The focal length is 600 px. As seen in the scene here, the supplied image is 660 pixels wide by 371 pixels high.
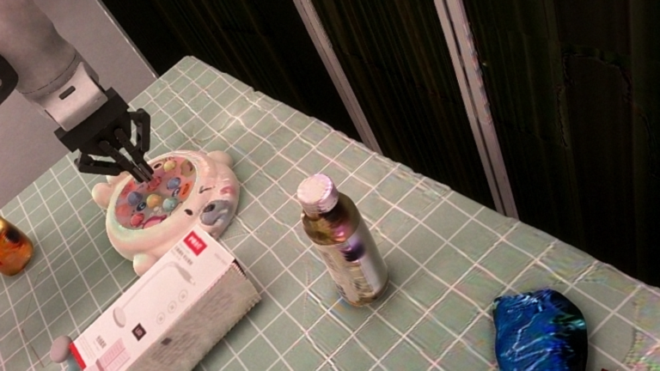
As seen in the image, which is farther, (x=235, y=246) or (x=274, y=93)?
(x=274, y=93)

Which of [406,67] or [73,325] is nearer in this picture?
[73,325]

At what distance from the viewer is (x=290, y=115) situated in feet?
3.222

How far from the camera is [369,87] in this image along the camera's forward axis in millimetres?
1233

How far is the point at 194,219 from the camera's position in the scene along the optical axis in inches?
33.60

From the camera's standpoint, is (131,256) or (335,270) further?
(131,256)

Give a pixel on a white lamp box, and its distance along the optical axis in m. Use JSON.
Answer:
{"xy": [175, 315], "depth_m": 0.689}

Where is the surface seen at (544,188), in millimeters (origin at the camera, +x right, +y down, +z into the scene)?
(339, 5, 952)

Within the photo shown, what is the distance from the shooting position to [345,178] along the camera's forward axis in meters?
0.842

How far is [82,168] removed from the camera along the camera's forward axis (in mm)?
831

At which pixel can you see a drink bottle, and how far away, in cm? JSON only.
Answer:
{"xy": [338, 246], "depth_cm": 61.8}

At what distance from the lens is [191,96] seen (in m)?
1.137

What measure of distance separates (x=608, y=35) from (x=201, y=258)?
0.522m

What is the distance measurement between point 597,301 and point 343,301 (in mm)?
276

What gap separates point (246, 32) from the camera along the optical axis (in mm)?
1345

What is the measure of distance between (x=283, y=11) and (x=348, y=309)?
73.2 centimetres

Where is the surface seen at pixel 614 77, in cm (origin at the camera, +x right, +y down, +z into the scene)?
(31.9, -12.1, 67.8)

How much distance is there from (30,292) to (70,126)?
366 millimetres

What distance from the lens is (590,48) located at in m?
0.670
